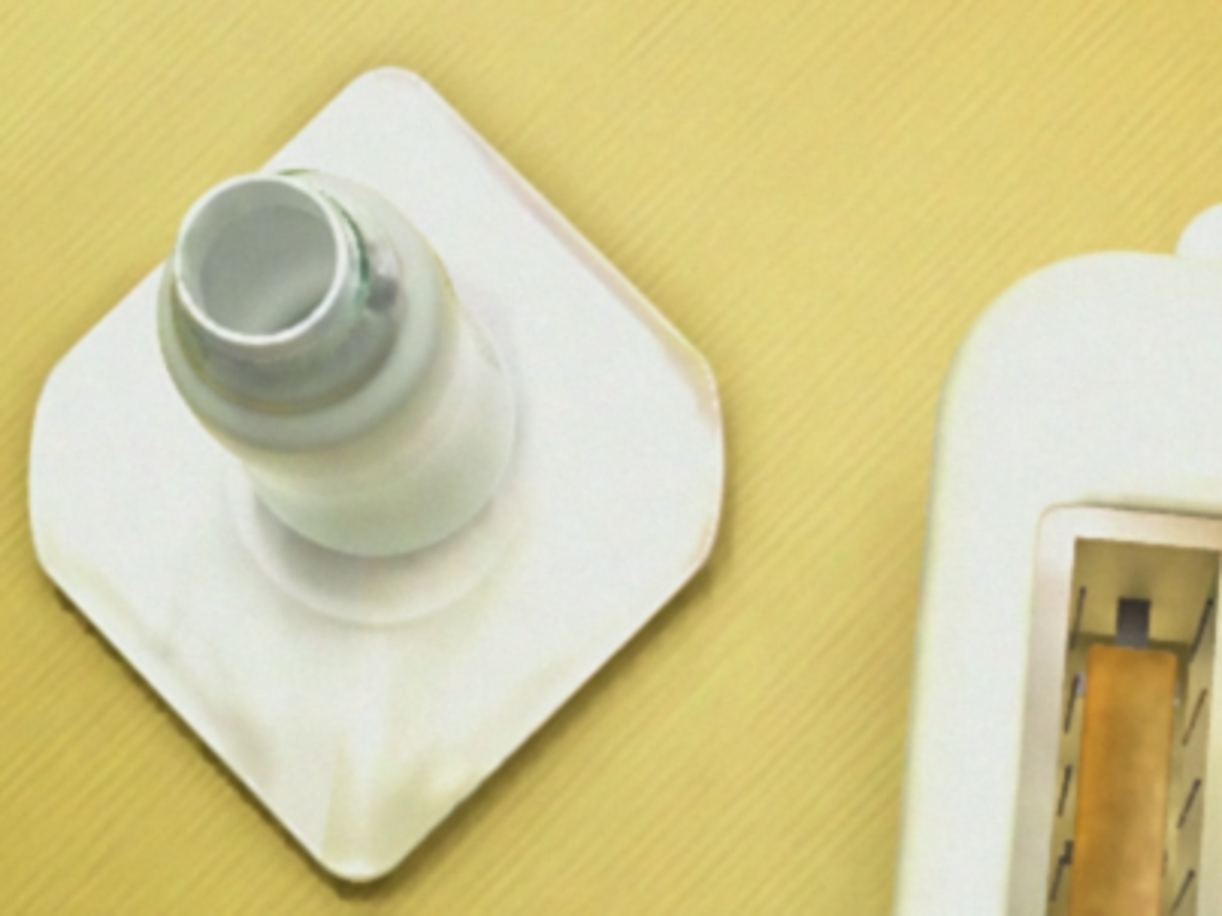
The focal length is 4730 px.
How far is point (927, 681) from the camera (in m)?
0.930
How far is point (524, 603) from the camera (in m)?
1.099
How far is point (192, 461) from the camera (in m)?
1.120
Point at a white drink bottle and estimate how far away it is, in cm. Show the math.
Position in the image: (291, 294)
Opposite edges: (215, 438), (450, 281)
Apparent span = sqrt((450 - 215)^2 + (438 - 281)^2) = 283 px
Physical span ≈ 5.9 cm
Distance = focal length * physical span / apparent span = 4730 * 5.9 / 283 = 98.6 cm
